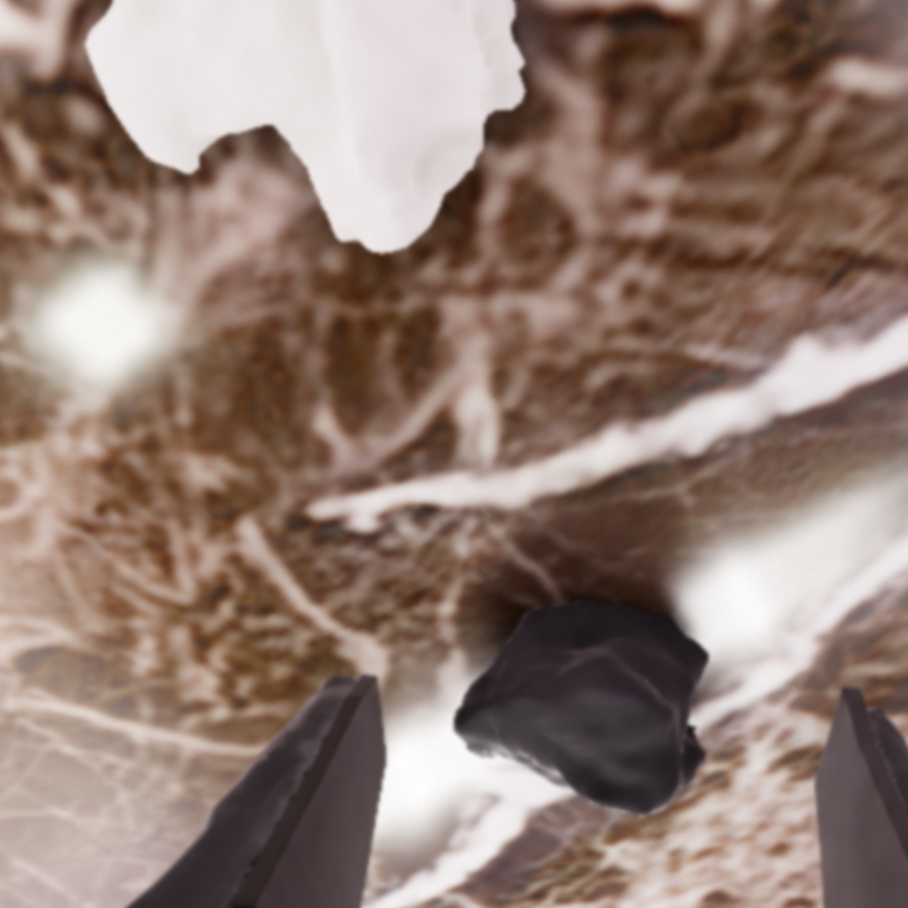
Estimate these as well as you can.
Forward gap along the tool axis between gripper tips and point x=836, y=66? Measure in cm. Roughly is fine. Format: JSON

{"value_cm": 2}

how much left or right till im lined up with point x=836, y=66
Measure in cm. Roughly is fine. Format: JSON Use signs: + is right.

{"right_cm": 2}

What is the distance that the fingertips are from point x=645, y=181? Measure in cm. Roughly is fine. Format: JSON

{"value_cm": 6}

